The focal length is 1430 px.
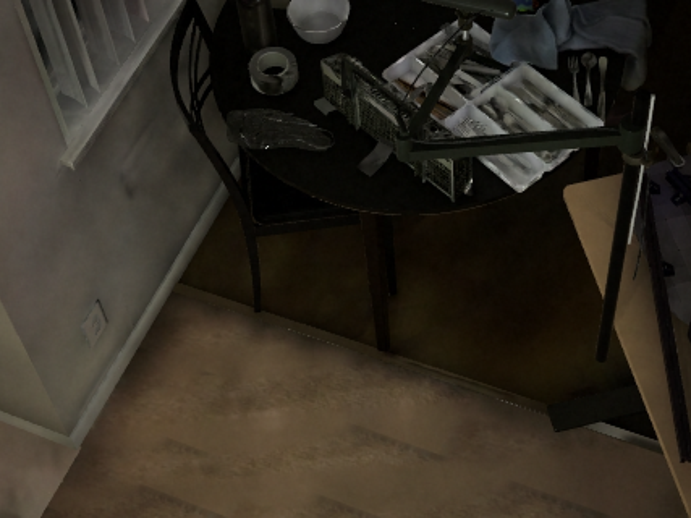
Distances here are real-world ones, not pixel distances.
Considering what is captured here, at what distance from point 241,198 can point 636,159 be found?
1463mm

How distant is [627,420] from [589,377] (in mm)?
159

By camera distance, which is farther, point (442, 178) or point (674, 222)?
point (442, 178)

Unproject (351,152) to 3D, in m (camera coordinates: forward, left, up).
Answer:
(3.483, -0.016, 0.258)

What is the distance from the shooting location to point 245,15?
355.0cm

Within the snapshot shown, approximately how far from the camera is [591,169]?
3870 millimetres

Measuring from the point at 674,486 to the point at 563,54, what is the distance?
1.154 m

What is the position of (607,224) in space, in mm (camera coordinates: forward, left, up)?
(3051, -561, 74)

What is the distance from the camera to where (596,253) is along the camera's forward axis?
118.52 inches

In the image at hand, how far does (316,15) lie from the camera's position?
12.273 ft

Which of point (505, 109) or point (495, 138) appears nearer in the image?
point (495, 138)

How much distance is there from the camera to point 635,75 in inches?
145.89

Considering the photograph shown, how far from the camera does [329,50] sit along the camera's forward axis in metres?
3.678

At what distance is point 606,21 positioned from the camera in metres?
3.607

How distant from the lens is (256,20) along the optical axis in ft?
11.668

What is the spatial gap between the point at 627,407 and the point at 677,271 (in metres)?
0.951

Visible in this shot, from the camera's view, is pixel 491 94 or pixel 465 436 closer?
pixel 491 94
